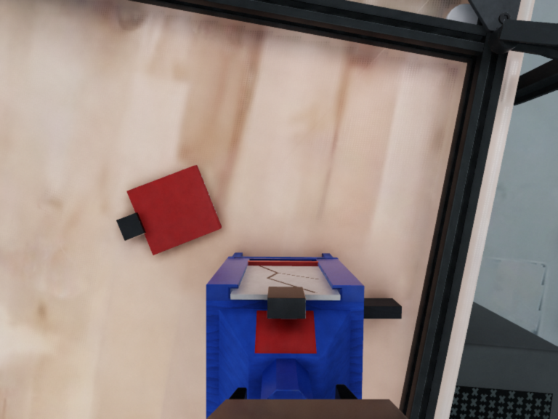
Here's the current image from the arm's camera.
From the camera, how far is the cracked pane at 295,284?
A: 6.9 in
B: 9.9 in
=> A
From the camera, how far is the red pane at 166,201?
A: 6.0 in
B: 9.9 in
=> B
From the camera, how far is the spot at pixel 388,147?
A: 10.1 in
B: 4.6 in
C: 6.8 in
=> A
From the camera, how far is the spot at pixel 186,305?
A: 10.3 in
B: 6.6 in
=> A
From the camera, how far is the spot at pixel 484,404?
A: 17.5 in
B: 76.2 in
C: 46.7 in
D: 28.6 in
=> A
